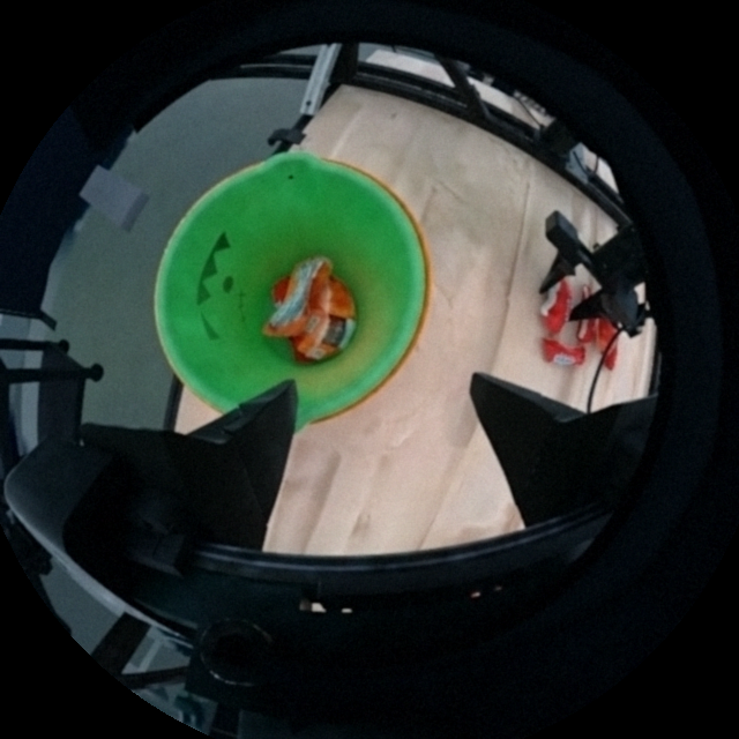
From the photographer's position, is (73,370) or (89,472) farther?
(73,370)

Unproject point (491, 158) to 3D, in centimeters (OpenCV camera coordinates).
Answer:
(18.2, -31.5, 29.9)

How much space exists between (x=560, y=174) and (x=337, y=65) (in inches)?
15.80

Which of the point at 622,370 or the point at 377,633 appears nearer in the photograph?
the point at 377,633

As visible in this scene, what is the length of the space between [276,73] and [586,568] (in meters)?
0.595

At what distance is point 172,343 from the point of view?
0.132m

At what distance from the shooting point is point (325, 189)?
0.157 metres

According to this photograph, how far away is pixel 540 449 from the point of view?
0.223ft

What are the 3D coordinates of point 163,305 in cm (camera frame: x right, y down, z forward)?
(-12.4, -3.9, 13.1)

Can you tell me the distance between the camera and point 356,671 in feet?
0.027

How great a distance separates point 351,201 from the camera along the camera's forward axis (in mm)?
159

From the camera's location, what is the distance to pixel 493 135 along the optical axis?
0.983 feet

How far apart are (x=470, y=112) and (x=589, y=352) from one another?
0.406 m

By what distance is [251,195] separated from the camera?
5.91 inches

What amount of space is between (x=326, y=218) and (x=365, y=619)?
22.2cm

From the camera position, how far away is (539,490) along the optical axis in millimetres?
68

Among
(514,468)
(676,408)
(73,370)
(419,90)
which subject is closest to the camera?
(676,408)
